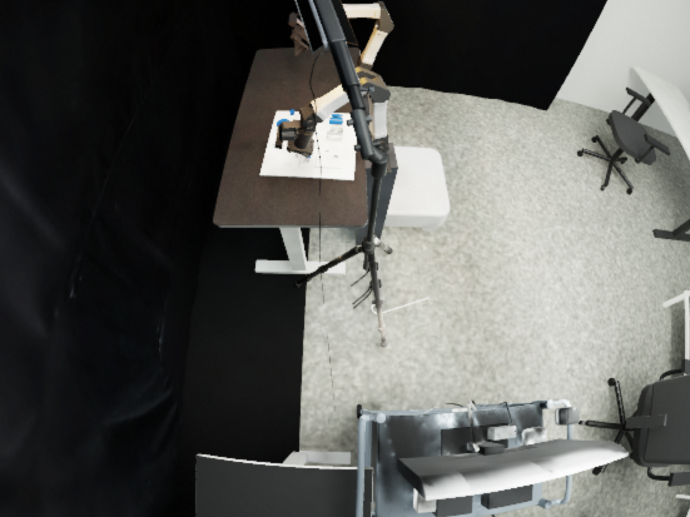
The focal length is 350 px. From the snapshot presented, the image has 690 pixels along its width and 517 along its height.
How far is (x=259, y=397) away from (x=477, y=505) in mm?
1211

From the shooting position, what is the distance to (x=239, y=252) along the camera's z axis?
2046 mm

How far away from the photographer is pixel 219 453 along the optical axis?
1580 millimetres

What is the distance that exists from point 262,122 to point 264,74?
382 mm

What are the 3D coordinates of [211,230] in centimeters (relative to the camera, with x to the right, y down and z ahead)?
(-84.8, -17.6, 209.9)

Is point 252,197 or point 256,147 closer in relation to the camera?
point 252,197

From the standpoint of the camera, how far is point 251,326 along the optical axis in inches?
73.64

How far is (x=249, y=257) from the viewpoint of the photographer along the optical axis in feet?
6.675

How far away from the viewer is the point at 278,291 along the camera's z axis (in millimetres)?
1957

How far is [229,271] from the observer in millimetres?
1996

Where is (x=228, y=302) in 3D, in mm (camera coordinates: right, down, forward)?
(-668, 251, 1920)

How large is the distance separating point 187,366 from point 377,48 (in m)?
1.919

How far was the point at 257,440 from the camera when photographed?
162.4cm

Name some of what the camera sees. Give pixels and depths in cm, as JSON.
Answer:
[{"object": "cart", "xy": [407, 465], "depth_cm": 81.4}]

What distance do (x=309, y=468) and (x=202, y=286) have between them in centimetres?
133.1

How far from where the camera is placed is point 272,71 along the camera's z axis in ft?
5.445

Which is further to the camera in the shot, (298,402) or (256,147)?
(298,402)

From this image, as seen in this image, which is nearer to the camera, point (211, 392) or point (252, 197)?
point (252, 197)
